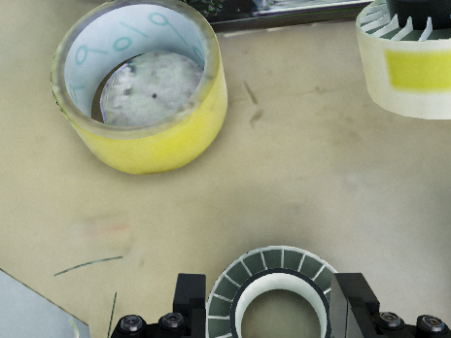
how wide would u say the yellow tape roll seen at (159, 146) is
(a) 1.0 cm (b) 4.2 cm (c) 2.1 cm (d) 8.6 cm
d
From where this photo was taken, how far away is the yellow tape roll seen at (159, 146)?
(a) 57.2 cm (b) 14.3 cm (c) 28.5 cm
c
